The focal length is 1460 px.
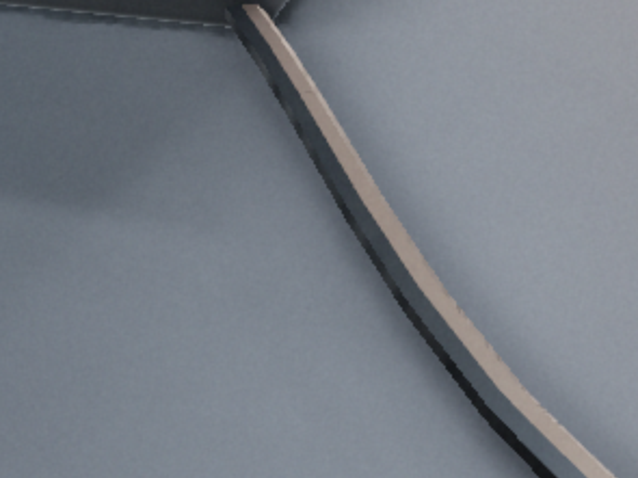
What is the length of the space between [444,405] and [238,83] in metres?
0.08

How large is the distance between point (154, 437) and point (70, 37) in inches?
4.02

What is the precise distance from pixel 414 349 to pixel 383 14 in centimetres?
7.6

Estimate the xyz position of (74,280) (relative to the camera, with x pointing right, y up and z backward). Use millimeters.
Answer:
(-38, -6, -225)

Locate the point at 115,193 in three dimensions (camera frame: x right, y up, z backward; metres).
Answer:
(-0.033, 0.007, -0.237)

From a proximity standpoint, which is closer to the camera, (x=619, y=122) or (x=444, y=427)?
(x=444, y=427)

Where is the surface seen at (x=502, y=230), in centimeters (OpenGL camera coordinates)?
(2.6, 0.1, -20.8)

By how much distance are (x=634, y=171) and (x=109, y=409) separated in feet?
0.27

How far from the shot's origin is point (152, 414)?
20.1 centimetres

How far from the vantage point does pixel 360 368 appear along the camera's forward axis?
0.20 metres

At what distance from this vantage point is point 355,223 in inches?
8.18

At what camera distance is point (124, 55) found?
0.26 meters

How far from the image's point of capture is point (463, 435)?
7.25 inches

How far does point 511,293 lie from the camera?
19.9 centimetres

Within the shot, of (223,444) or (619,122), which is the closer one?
(223,444)

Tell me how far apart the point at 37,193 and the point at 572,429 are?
4.12 inches

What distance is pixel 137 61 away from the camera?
0.26 meters

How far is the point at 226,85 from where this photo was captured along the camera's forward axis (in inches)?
9.82

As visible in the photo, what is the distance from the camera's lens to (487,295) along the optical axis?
20.0cm
